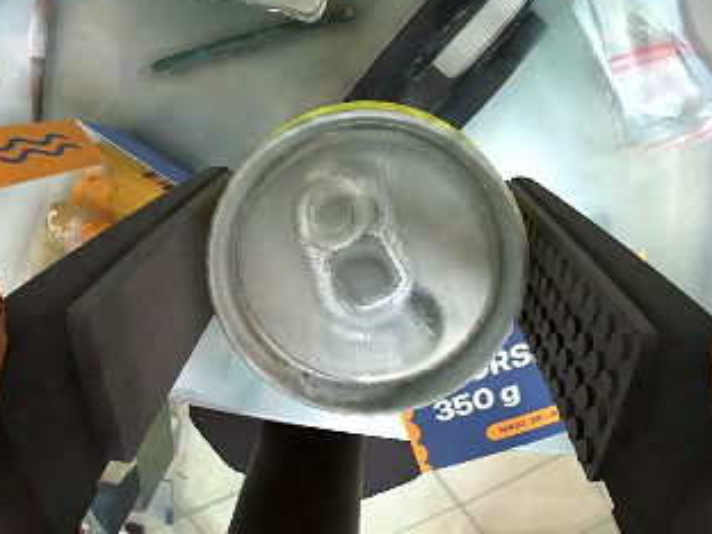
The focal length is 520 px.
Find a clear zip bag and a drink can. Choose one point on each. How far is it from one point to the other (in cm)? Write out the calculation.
Clear zip bag: at (644, 7), depth ≈ 25.7 cm
Drink can: at (405, 238), depth ≈ 8.0 cm
Difference in the image plane ≈ 23.7 cm
Depth difference = 25.7 − 8.0 = 17.7 cm
Straight-line distance = √(difference in the image plane² + depth difference²) = √(23.7² + 17.7²) = 29.6 cm
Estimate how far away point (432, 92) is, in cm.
21.4
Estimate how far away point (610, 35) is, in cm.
27.1
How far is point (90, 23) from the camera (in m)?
0.286
